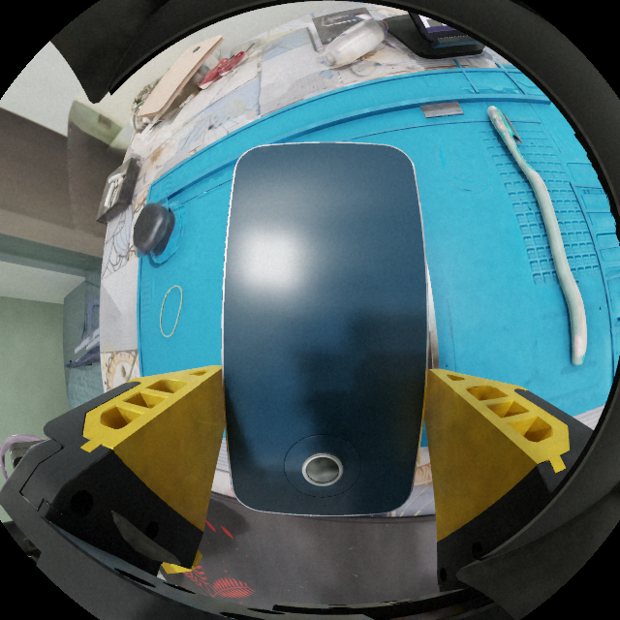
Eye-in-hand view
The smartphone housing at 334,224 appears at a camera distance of 90 millimetres.
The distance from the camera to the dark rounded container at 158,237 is 204 millimetres.
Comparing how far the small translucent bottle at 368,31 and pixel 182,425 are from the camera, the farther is the small translucent bottle at 368,31.
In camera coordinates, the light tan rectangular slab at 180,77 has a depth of 197 millimetres.
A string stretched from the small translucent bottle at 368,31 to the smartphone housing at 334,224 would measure 260 millimetres.
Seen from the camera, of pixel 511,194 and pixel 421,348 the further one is pixel 511,194.
